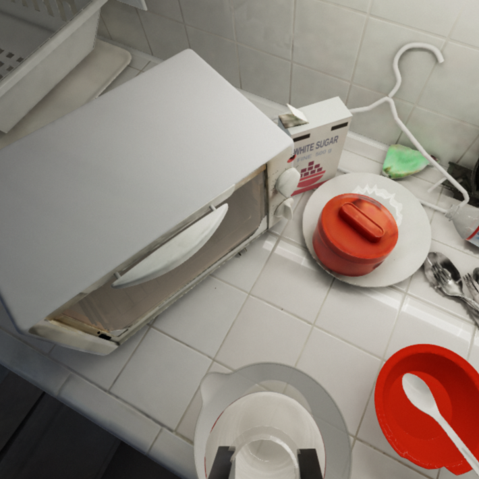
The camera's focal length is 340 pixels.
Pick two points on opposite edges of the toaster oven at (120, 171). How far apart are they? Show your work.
Real size ~ 28.0 cm
Edge pixels: (84, 104), (185, 292)
Apparent size = sqrt((185 - 84)**2 + (292 - 104)**2) = 213 px
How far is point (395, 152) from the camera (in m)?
0.625
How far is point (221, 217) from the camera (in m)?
0.379
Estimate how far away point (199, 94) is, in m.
0.441
